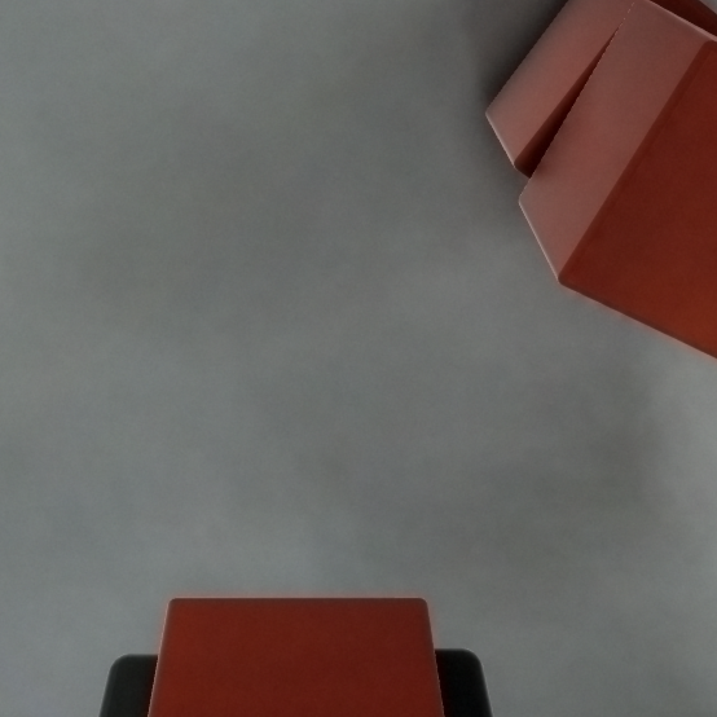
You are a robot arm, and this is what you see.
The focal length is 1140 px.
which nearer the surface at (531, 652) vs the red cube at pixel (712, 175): The red cube at pixel (712, 175).
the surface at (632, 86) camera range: 11.5 cm.
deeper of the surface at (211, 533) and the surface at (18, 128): The surface at (211, 533).
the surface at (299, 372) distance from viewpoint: 17.2 cm.
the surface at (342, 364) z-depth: 17.2 cm.
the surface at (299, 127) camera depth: 15.6 cm.
